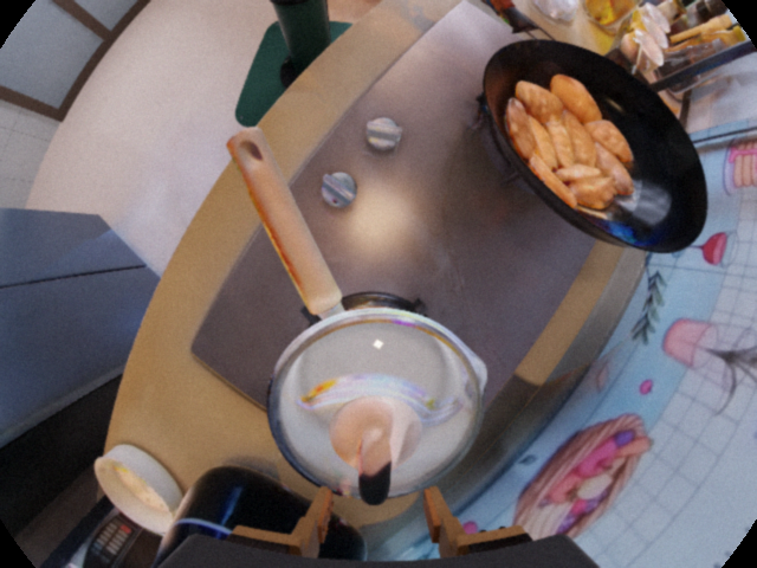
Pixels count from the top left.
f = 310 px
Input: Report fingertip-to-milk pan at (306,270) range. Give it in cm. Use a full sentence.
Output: The gap from the gripper tips to the milk pan at (306,270) is around 16.1 cm.
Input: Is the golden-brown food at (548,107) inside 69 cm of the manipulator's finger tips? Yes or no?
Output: yes
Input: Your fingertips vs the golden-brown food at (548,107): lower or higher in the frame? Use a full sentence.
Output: The fingertips are lower in the frame.
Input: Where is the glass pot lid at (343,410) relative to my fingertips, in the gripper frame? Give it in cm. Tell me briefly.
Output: It's 2.7 cm left, 2.8 cm up and 8.2 cm forward.
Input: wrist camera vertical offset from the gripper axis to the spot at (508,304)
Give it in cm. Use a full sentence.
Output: Looking through the wrist camera, the vertical separation between the gripper's forward line and the spot at (508,304) is 11.5 cm up.
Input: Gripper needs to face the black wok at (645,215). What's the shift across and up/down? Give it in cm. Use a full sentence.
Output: Getting the TCP in line with the black wok takes 31.8 cm right and 21.0 cm up.
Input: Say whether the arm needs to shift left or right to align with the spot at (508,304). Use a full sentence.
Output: To line up with the spot at (508,304), the gripper must shift right.
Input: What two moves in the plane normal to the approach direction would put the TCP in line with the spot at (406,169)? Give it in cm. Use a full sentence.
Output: Relative to where the gripper currently aims, the spot at (406,169) lies 3.5 cm right and 28.3 cm up.
